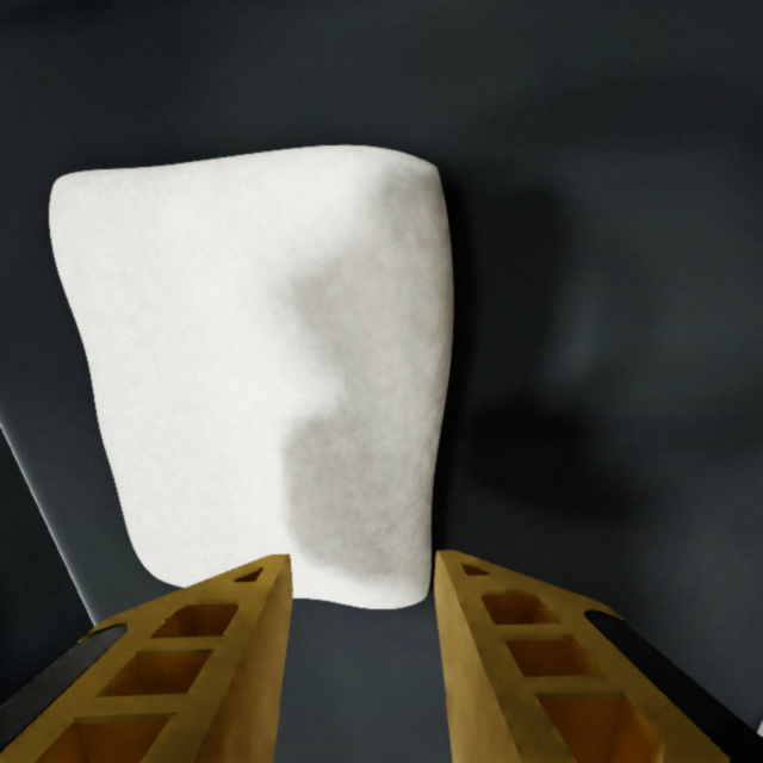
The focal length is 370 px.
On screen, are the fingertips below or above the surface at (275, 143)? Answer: Below.
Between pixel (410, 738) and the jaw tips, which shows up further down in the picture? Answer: Pixel (410, 738).
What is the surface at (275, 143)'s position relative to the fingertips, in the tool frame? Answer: Left by 26 mm / up by 102 mm / forward by 63 mm.
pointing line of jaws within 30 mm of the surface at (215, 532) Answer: No.
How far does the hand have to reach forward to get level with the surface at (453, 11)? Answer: 56 mm.
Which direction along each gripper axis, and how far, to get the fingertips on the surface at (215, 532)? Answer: Left by 57 mm / down by 29 mm / forward by 45 mm.
